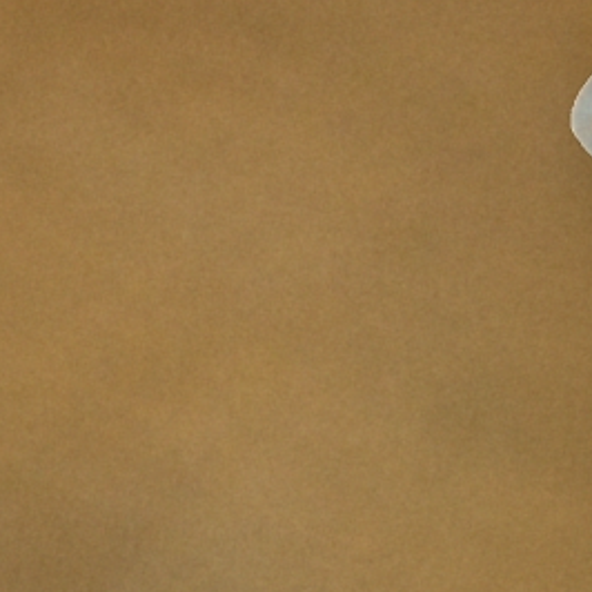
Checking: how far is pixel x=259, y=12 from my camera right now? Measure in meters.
0.961
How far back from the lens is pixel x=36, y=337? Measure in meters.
0.930
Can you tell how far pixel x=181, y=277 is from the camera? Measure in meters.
0.935
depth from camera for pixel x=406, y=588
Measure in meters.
0.902
